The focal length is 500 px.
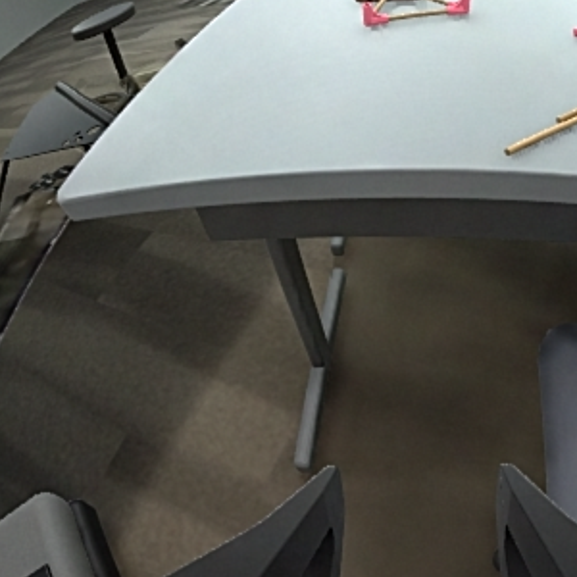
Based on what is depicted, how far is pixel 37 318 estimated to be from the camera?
127.1 cm

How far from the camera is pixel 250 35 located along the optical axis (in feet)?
1.612

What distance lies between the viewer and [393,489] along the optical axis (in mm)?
741

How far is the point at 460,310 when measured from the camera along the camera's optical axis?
93.9 cm

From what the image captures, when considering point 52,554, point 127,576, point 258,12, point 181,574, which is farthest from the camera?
point 127,576

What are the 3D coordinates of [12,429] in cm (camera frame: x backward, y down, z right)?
(-104.3, 30.3, -68.1)

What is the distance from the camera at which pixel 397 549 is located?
2.215ft

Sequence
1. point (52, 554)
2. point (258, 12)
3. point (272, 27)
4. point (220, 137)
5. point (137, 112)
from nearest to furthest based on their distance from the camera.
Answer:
1. point (220, 137)
2. point (137, 112)
3. point (272, 27)
4. point (258, 12)
5. point (52, 554)

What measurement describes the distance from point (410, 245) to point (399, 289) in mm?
134

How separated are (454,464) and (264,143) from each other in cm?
63.6

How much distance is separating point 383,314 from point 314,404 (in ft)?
0.827

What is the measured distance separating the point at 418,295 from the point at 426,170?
754mm

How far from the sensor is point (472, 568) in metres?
0.621

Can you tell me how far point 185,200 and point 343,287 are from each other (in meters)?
0.726

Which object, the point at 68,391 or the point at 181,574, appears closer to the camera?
the point at 181,574

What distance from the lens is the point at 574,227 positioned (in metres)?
0.357

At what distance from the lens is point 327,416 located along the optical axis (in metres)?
0.862

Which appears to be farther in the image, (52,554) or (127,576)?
(127,576)

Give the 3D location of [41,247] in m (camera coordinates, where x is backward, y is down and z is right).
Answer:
(-1.501, -0.152, -0.816)

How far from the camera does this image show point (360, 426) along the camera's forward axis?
0.833 metres

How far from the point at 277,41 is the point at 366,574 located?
721 mm

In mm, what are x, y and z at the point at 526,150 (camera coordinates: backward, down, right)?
(-260, -85, 134)

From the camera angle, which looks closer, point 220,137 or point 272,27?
point 220,137
